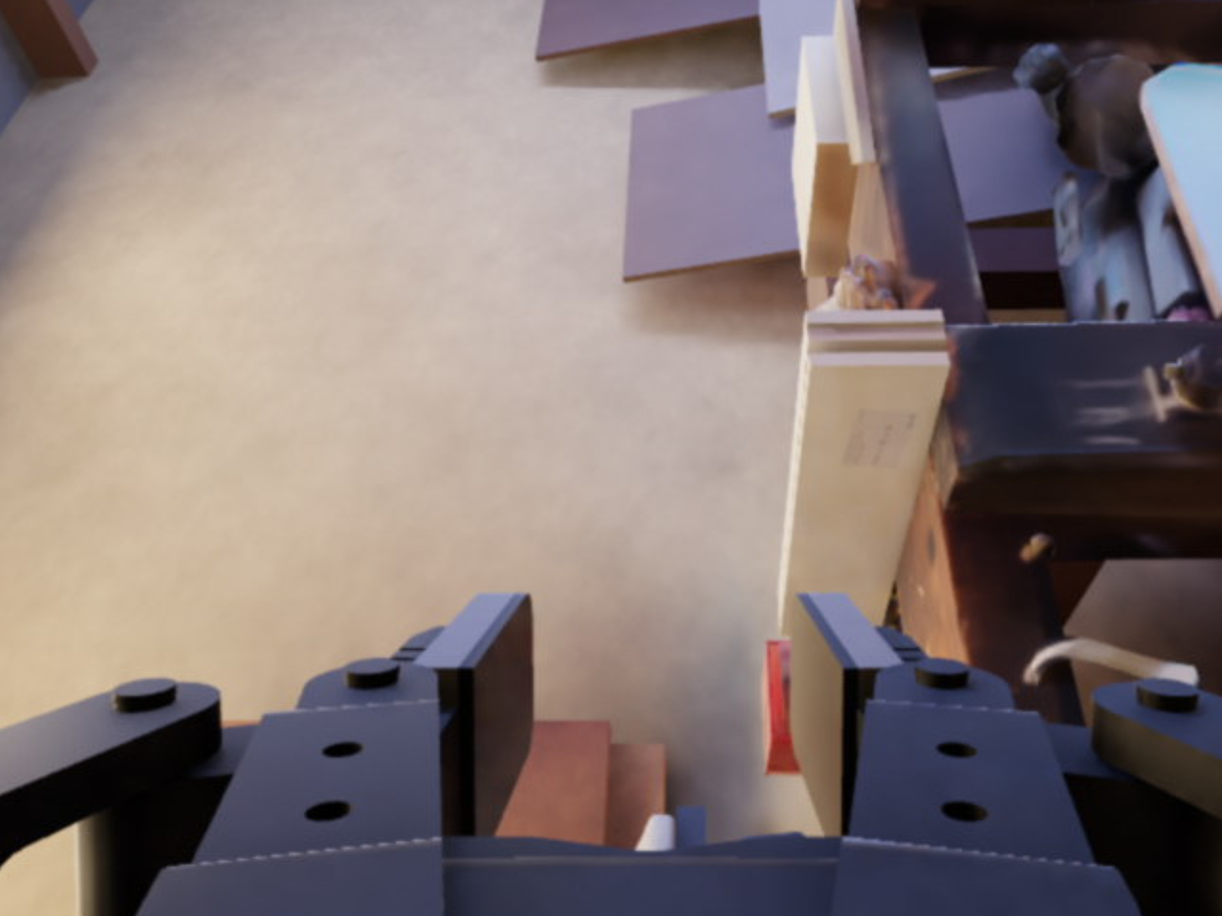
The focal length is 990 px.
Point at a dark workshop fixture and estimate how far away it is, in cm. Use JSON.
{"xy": [1163, 398], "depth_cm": 80.7}
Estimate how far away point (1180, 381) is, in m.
0.791
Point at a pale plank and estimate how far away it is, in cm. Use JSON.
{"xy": [859, 104], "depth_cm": 115.9}
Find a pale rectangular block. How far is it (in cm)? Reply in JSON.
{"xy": [821, 88], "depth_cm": 130.2}
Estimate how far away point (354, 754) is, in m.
0.063
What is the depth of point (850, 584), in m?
1.050
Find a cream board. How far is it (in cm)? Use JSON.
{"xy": [848, 511], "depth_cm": 95.3}
